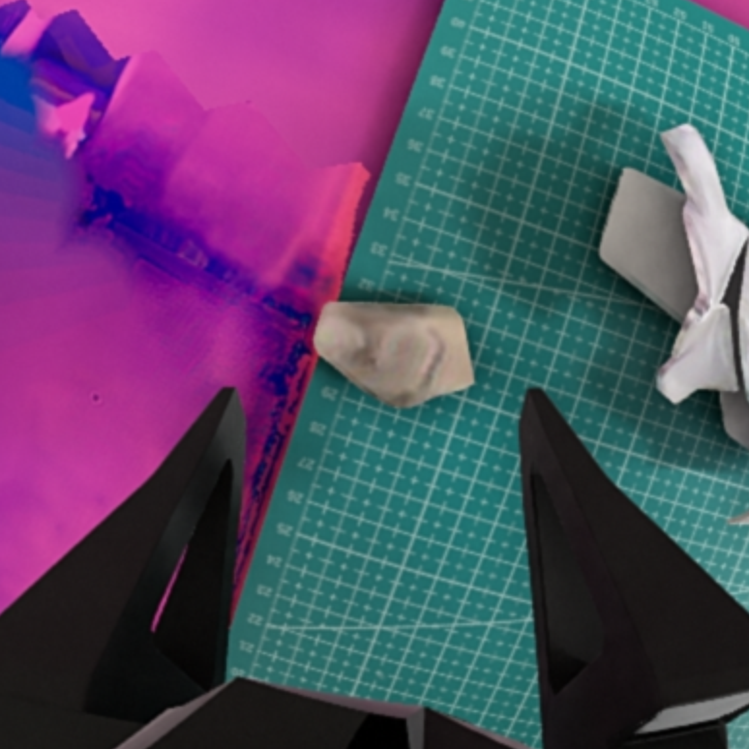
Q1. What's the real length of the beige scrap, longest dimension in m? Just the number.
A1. 0.04

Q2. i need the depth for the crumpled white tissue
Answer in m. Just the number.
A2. 0.13

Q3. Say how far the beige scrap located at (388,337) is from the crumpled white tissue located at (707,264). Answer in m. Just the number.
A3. 0.08

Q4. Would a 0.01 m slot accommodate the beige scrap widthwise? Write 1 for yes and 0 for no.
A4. 0

